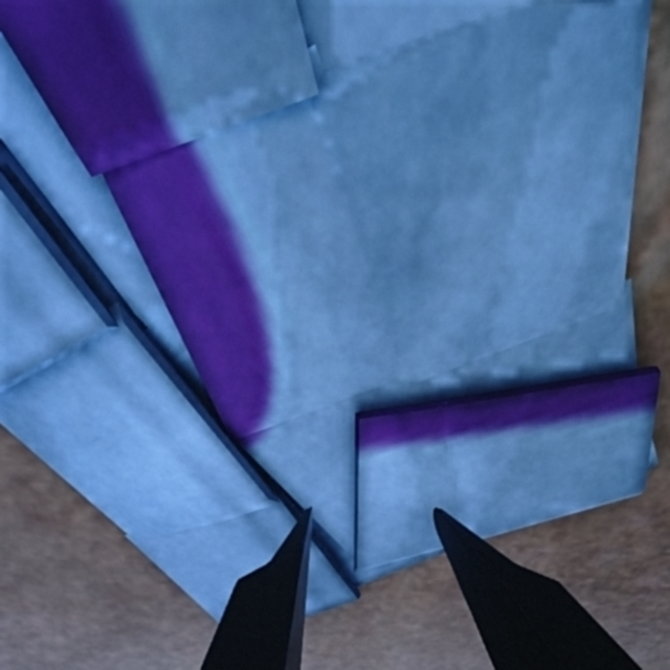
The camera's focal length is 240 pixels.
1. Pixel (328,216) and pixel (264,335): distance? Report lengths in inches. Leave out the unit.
1.6
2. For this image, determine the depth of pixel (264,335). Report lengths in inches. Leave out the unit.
3.0
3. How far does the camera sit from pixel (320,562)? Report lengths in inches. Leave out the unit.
4.4
